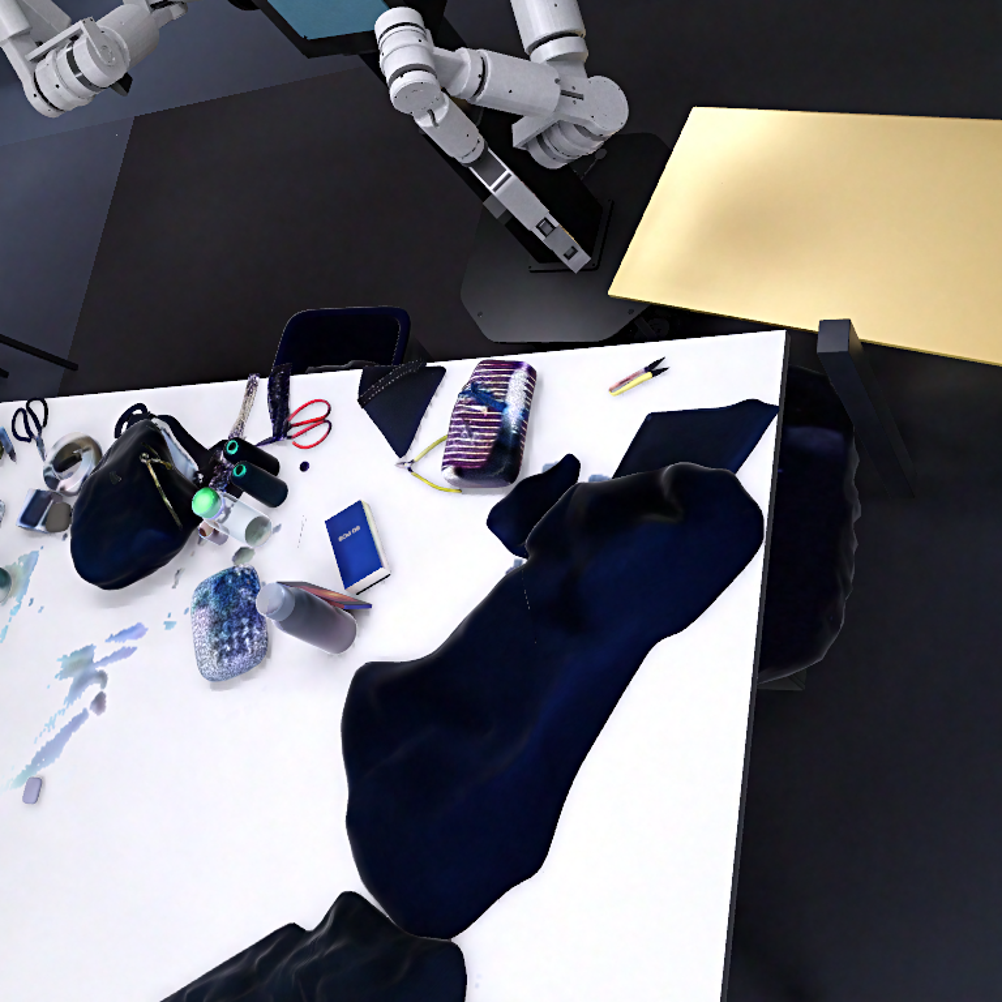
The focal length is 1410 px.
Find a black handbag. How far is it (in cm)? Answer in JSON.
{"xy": [124, 542], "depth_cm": 258.0}
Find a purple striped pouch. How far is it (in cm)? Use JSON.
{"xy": [501, 423], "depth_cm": 234.3}
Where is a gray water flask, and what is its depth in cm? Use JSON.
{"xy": [338, 624], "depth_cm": 236.3}
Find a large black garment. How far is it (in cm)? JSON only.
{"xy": [442, 765], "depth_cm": 218.3}
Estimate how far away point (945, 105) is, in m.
3.125
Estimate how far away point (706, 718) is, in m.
2.057
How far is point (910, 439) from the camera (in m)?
2.881
